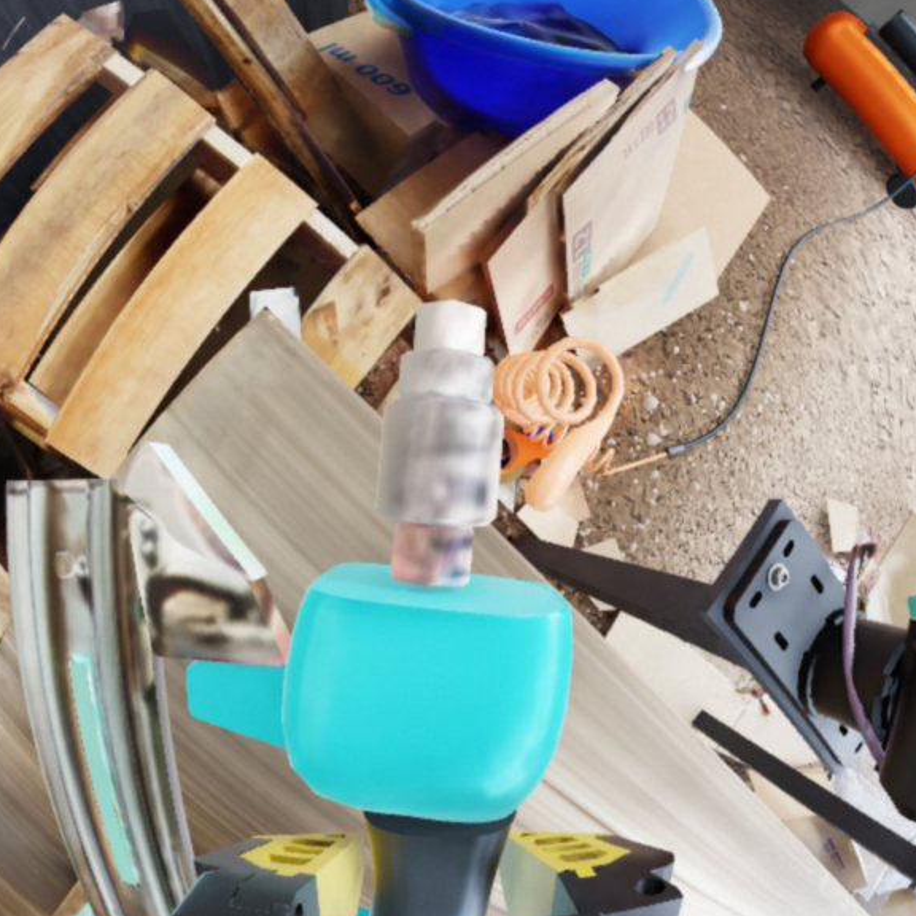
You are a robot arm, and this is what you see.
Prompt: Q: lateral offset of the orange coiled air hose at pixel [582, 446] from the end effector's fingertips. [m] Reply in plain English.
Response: Measured sideways from the fingers, the position of the orange coiled air hose at pixel [582, 446] is 0.064 meters right.

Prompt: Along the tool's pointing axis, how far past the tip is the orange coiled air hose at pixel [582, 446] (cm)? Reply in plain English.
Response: In the gripper's forward direction, the gap from the tips to the orange coiled air hose at pixel [582, 446] measures 5.5 centimeters.

